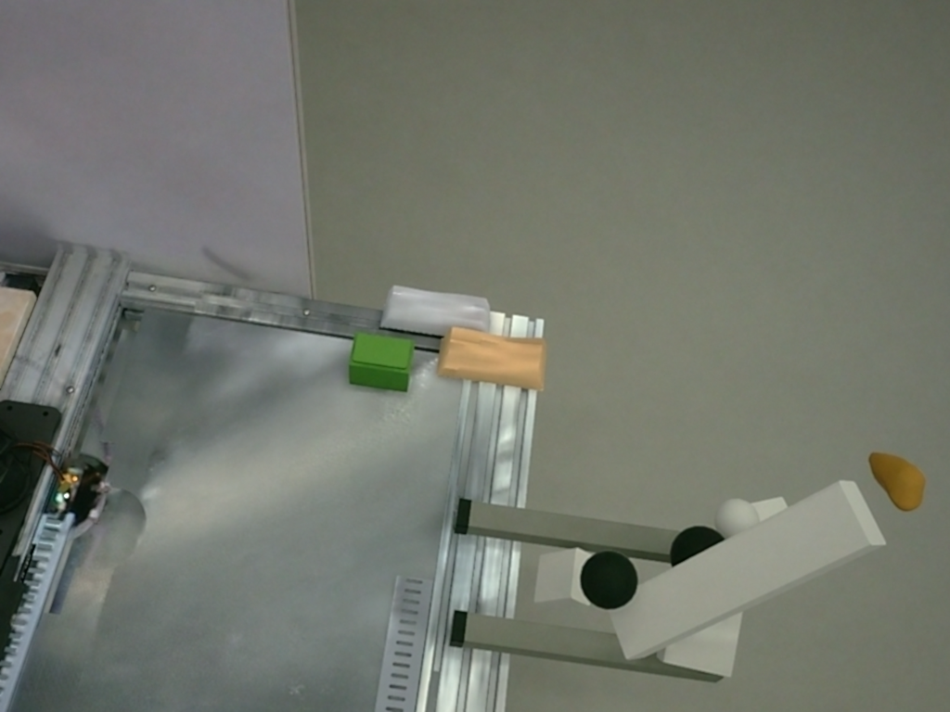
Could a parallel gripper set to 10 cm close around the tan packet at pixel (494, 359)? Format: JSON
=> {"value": true}
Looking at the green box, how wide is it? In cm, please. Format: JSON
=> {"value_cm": 7}
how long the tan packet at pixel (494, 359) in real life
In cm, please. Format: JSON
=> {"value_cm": 13}
